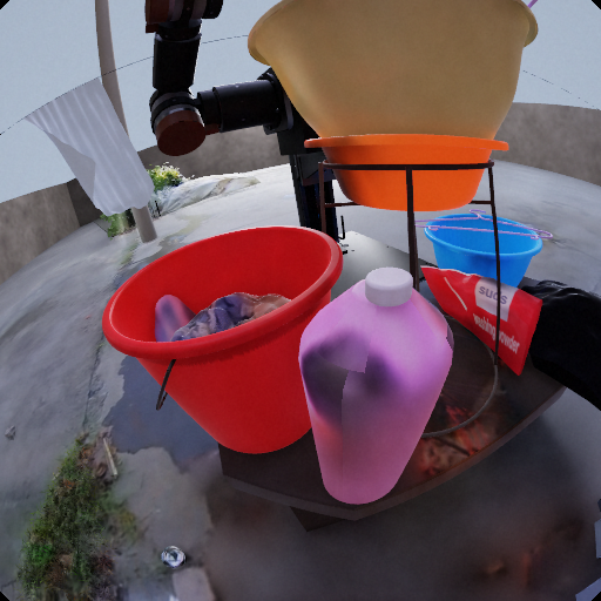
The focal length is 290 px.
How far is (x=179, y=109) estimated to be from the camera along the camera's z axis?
20.52 inches

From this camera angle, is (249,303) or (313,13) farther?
(249,303)

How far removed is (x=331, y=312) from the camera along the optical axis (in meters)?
0.207

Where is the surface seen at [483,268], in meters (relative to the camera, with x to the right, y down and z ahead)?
(0.445, -0.079, 0.603)

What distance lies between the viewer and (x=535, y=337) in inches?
17.85

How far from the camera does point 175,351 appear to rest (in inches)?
9.09

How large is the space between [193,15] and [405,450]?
78.7cm

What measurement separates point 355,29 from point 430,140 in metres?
0.125

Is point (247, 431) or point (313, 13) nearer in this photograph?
point (313, 13)

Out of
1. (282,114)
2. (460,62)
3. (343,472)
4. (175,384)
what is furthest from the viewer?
(282,114)

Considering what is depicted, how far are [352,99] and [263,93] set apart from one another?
0.503 meters

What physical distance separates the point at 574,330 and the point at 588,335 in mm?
35

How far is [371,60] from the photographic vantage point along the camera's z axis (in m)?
0.187

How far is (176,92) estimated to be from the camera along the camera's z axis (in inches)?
20.36

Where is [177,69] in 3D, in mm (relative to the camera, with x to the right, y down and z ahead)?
(-273, -513, 456)

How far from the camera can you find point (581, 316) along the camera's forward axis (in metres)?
0.388

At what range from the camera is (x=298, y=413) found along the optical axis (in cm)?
38.6
